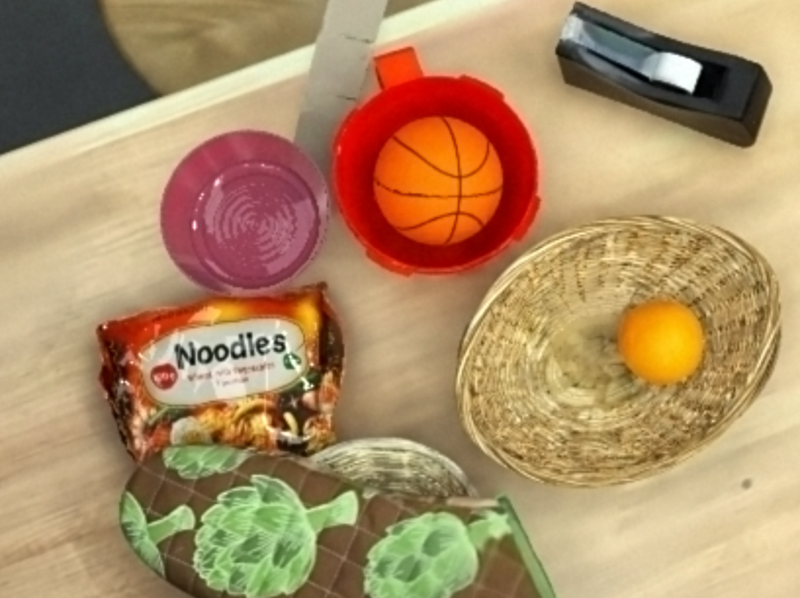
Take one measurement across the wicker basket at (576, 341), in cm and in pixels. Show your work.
Actual size ≈ 19.3 cm
Endpoints: (570, 488), (661, 215)
Size in pixels = √((661 - 570)² + (488 - 215)²) = 288 px
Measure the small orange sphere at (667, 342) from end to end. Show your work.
Actual size ≈ 5.8 cm
Endpoints: (618, 342), (704, 342)
Size in pixels = 704 - 618 = 86 px
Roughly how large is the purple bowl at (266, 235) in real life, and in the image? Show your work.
Actual size ≈ 11.7 cm
Endpoints: (160, 213), (330, 213)
Size in pixels = 330 - 160 = 170 px
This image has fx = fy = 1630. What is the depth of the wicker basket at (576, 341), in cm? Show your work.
Distance = focal length · actual size / size in pixels = 1630 · 19.3 / 288 = 109.2 cm
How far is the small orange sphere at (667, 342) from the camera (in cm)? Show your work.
Distance = focal length · actual size / size in pixels = 1630 · 5.8 / 86 = 109.9 cm
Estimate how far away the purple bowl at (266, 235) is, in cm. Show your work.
Distance = focal length · actual size / size in pixels = 1630 · 11.7 / 170 = 112.2 cm
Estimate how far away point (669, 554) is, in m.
1.13
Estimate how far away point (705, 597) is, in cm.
111.9
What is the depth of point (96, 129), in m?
1.19
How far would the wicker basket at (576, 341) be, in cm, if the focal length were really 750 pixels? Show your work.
Distance = focal length · actual size / size in pixels = 750 · 19.3 / 288 = 50.3 cm
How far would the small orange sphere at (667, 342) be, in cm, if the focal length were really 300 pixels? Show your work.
Distance = focal length · actual size / size in pixels = 300 · 5.8 / 86 = 20.2 cm
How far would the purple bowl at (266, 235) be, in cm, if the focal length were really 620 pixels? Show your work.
Distance = focal length · actual size / size in pixels = 620 · 11.7 / 170 = 42.7 cm
